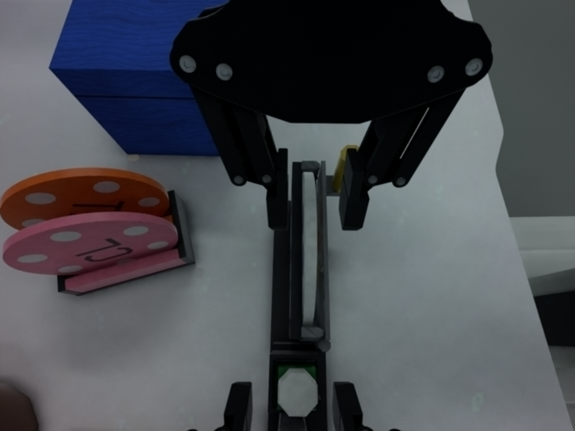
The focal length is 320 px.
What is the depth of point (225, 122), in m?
0.105
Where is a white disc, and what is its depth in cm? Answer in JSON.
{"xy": [311, 247], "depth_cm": 16.8}
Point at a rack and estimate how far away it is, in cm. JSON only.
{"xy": [172, 262], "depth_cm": 26.0}
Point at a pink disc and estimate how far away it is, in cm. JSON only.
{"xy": [81, 233], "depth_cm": 19.2}
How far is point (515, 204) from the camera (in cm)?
110.8
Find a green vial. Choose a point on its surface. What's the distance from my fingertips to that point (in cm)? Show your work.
Where the fingertips would meet: pixel (292, 397), depth ≈ 13.8 cm
Green vial: pixel (299, 389), depth ≈ 15.4 cm
Forward = object depth - fingertip depth = 15.4 - 13.8 = 1.6 cm
Right of the fingertips ≈ 0.4 cm
Down from the fingertips ≈ 0.6 cm
Distance = sqrt(forward^2 + right^2 + down^2) = sqrt(1.6^2 + 0.4^2 + 0.6^2) = 1.8 cm
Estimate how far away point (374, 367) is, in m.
0.254
